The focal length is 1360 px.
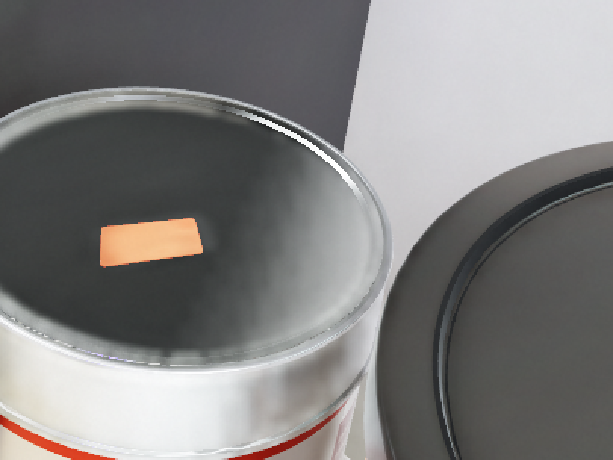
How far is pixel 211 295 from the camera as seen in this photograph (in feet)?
0.809

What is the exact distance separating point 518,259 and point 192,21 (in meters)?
0.133

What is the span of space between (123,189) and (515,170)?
0.249 feet

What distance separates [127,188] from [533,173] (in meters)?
0.079

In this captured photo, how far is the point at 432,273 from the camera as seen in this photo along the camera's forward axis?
0.227 meters

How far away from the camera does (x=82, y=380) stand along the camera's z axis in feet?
0.758

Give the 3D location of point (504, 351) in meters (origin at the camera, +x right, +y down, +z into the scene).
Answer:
(0.031, 0.019, 0.218)

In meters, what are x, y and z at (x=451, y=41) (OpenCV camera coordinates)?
(0.043, -0.055, 0.400)

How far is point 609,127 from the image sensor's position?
1.231 ft

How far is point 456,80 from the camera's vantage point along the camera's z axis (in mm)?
405

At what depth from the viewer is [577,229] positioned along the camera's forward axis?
0.809ft

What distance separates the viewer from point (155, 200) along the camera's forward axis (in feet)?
0.874

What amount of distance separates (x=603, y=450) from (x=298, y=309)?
0.212 ft

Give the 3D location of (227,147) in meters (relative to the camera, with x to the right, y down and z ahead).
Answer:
(-0.016, -0.017, 0.284)

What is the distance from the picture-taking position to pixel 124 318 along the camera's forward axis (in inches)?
9.38

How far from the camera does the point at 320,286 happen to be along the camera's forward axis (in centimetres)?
25.3
